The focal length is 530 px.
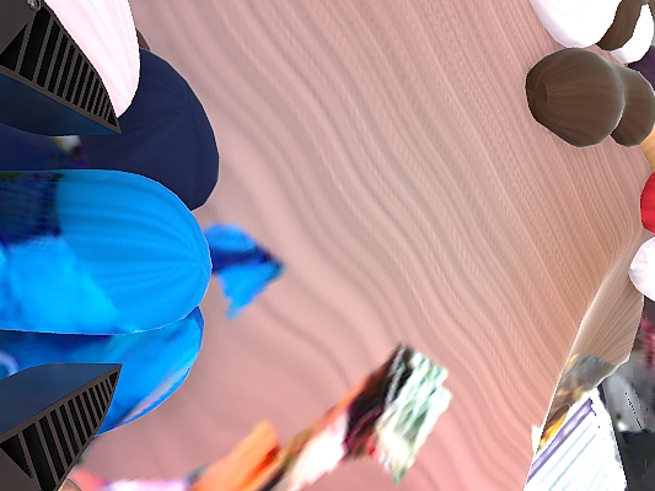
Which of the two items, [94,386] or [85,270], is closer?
[94,386]

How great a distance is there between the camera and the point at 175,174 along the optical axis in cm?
20.1

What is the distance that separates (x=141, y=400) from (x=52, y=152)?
0.316 feet

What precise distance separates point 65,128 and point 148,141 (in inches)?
1.64

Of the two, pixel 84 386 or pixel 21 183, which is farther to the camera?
pixel 21 183

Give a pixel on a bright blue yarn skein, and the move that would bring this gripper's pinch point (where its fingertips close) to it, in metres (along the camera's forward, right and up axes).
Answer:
(16, 242), offset (0.000, -0.027, 0.002)

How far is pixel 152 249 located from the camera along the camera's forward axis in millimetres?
182

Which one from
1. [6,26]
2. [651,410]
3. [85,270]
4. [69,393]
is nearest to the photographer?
[6,26]

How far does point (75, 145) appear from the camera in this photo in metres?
0.193

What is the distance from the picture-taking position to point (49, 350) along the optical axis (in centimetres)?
19.6

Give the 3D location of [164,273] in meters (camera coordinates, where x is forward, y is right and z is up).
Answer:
(0.183, -0.056, -0.009)

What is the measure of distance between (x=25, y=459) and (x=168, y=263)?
7.7 cm

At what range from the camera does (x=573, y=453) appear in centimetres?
78.3

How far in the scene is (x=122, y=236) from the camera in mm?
180

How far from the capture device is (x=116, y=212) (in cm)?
18.2

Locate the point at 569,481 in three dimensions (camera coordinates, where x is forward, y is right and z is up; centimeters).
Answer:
(77.9, 35.6, -34.8)

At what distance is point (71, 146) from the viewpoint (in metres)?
0.193

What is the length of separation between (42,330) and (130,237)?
4.3 centimetres
